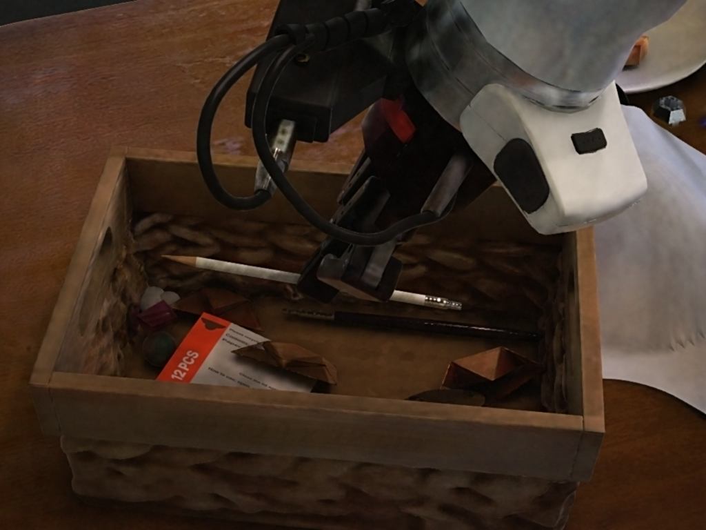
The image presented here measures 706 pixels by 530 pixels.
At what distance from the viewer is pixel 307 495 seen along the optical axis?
718 millimetres

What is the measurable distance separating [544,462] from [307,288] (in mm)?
162

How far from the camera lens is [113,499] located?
0.747 meters

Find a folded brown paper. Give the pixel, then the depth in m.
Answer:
[218,301], 0.834 m

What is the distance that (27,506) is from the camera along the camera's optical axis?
0.749m

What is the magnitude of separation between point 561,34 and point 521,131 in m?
0.045

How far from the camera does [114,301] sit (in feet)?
2.583

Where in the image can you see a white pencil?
(187,259)

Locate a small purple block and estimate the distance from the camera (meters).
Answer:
(149, 321), 0.813 meters

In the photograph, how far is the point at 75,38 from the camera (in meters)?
1.075

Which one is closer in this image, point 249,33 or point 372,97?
point 372,97

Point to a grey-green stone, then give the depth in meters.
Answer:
(158, 355), 0.806 meters

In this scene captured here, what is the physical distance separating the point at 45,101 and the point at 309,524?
0.450m

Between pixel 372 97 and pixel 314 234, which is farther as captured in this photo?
pixel 314 234

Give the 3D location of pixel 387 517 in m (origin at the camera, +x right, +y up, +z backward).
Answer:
(0.020, -0.144, -0.727)

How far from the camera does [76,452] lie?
71.6cm

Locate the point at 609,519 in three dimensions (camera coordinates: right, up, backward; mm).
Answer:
(151, -150, -749)

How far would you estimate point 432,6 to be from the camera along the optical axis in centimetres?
56.5

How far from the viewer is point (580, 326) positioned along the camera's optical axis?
698 mm

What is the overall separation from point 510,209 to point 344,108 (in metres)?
0.268

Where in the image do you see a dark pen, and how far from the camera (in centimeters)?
[414, 326], 83.6 centimeters

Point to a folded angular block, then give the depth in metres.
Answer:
[487, 370], 0.788 metres

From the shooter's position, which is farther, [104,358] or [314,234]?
[314,234]
